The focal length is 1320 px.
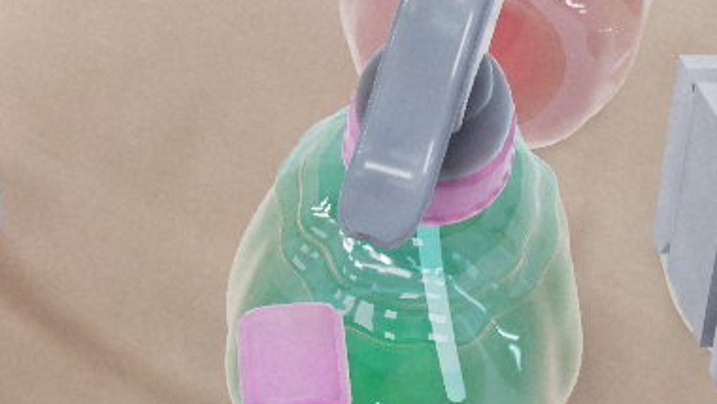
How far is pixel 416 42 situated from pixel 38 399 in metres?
0.200

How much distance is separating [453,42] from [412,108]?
0.012 m

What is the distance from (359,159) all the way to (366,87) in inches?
1.02

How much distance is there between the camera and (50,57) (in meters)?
0.406

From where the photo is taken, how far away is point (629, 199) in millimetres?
389

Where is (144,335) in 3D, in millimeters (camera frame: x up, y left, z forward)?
(-37, 60, 366)

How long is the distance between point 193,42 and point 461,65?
8.82 inches

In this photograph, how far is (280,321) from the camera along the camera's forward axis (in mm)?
157

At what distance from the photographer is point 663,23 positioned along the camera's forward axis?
0.418m

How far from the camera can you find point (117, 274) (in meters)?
0.374

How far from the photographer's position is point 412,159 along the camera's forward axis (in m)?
0.201

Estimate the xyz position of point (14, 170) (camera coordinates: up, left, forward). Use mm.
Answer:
(9, 102, 388)

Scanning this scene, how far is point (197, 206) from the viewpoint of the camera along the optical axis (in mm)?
384

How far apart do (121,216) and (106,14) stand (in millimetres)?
71

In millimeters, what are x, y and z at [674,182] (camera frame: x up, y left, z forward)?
(1, -18, 78)

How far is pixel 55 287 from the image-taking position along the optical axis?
371 millimetres

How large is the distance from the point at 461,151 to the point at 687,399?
169mm

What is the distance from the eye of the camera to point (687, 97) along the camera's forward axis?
0.246 feet
